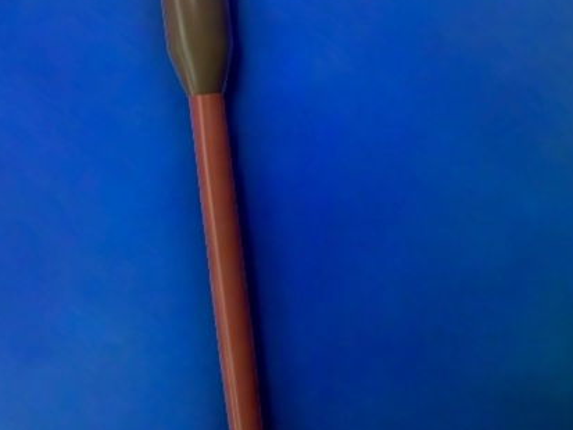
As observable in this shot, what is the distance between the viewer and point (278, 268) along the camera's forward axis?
0.128 metres

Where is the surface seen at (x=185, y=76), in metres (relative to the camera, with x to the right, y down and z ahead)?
(-0.013, -0.018, 0.118)

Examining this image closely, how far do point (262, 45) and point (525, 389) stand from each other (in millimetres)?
63

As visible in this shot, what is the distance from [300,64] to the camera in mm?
124

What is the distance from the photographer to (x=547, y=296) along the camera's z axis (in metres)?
0.129

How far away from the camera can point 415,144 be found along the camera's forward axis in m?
0.126

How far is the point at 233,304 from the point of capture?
0.122m

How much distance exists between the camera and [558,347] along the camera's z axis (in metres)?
0.130

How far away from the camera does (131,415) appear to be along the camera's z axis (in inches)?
5.14

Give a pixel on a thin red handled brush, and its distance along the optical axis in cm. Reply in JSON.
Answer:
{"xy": [193, 10], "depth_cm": 11.5}

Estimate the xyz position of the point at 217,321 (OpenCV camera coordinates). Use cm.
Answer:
(-1.0, 1.5, 12.4)

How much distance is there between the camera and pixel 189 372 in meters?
0.130
